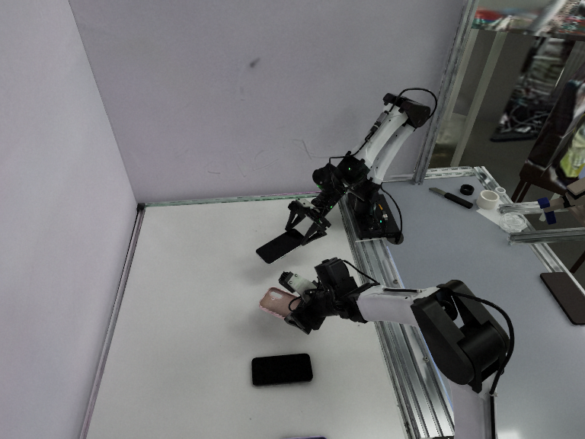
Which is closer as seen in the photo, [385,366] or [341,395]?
[341,395]

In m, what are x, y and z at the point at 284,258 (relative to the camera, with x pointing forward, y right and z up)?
(1.237, -0.027, -0.124)

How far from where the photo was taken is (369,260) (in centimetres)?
123.4

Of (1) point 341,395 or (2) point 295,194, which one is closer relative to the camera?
(1) point 341,395

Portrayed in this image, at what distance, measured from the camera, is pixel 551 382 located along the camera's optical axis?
971mm

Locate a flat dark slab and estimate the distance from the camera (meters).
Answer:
[581, 313], 1.100 meters

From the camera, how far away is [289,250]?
3.702ft

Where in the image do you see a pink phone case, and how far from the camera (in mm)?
(269, 305), 1043 mm

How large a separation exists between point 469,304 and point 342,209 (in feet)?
2.715

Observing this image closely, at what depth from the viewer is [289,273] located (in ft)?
3.134

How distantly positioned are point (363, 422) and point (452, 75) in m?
0.996

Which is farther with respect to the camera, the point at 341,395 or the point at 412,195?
the point at 412,195

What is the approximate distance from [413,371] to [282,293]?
371 millimetres

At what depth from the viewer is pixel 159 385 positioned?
0.933 meters

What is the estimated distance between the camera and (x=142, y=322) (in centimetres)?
105.8

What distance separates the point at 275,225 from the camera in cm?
134.4

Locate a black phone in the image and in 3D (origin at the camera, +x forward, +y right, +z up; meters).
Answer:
[294,241], at (1.153, 0.004, -0.064)

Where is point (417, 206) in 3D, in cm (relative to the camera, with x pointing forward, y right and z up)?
(141.9, 43.4, 4.6)

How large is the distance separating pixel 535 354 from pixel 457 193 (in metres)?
0.619

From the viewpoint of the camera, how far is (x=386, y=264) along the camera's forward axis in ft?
3.975
